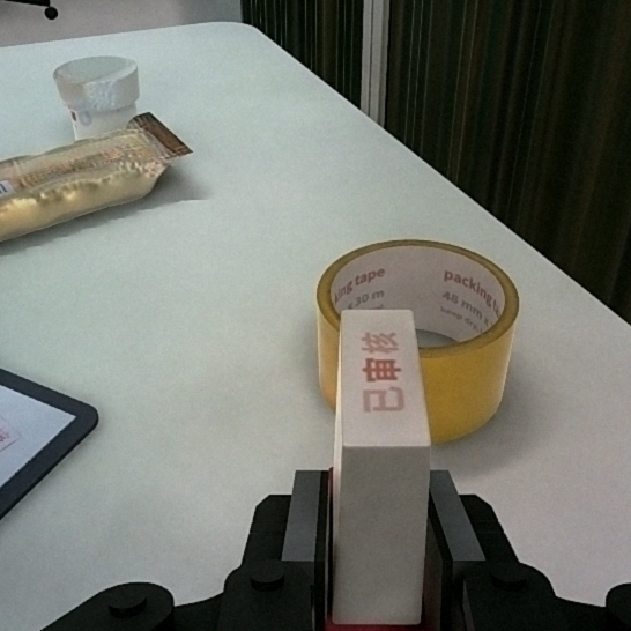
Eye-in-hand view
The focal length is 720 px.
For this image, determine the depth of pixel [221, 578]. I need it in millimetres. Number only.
256
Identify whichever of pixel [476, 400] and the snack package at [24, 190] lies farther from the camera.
snack package at [24, 190]
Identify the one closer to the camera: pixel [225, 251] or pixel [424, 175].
pixel [225, 251]
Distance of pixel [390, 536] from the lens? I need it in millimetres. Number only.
108
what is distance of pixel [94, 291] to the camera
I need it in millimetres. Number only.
400
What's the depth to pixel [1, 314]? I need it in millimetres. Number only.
386
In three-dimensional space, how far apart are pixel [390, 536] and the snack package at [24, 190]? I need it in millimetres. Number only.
391
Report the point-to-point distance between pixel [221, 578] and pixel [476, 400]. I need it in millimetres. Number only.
124
